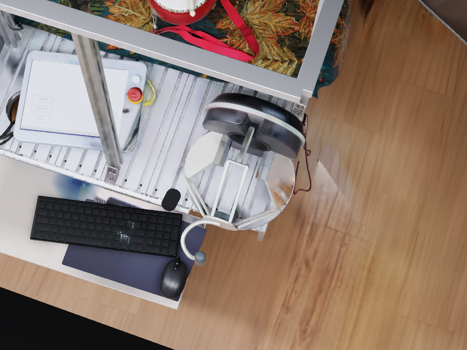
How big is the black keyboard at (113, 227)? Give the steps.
Actual size: about 35.8 cm
Opposite edges: (34, 217), (179, 236)
Apparent size = sqrt((179 - 34)^2 + (236 - 217)^2) = 146 px
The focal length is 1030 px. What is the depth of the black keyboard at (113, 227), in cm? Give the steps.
Distance from the camera = focal length * actual size / apparent size = 1030 * 35.8 / 146 = 252.6 cm
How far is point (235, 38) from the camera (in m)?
2.725
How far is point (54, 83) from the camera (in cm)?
260.7
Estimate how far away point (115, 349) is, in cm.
102.7
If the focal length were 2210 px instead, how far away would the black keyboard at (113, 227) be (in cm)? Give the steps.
Distance from the camera = focal length * actual size / apparent size = 2210 * 35.8 / 146 = 541.9 cm
